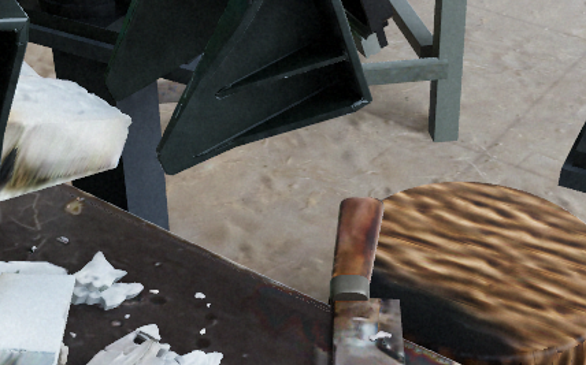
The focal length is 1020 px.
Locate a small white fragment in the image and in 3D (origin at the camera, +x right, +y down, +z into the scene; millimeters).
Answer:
(121, 294), at (-80, 52, 476)

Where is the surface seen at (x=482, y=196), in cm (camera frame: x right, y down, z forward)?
(18.2, 1.3, 97.4)

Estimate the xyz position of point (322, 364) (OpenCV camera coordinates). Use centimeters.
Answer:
(1.3, 7.9, 44.6)

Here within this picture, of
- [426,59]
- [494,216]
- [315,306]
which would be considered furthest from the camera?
[426,59]

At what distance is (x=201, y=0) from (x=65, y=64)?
1.133ft

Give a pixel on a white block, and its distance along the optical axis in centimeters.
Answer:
(33,304), 43.4 centimeters

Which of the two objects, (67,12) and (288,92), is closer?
(288,92)

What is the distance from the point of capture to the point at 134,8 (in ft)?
1.331

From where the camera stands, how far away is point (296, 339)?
0.458 metres

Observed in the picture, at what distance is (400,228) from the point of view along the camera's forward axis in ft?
3.058

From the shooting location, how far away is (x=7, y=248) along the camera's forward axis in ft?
1.674

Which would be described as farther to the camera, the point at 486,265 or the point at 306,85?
the point at 486,265

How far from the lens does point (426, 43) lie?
1.409 metres

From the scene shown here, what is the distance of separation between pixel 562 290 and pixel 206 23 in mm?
537

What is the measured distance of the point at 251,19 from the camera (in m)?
0.343

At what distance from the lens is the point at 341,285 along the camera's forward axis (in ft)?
1.560

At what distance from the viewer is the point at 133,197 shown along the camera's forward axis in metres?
0.794

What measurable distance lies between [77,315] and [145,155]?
0.333 m

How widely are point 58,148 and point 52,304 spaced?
91mm
